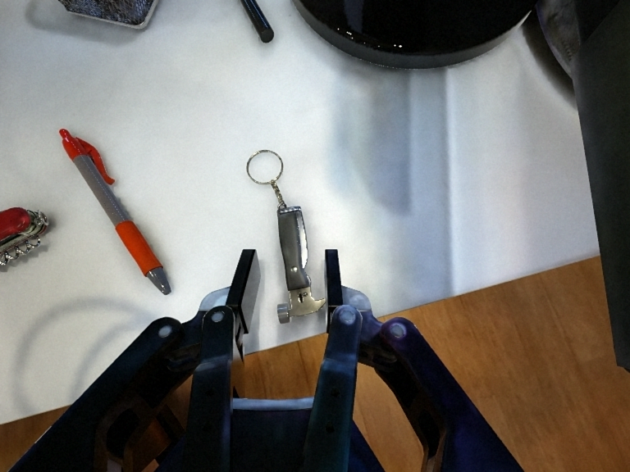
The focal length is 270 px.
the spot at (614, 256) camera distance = 0.06 metres
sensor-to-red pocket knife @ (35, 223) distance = 0.17 metres
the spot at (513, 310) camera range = 0.86 metres
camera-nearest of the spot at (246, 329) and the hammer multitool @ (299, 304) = The spot at (246, 329)
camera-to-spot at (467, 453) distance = 0.07 metres
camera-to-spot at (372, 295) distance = 0.17 metres
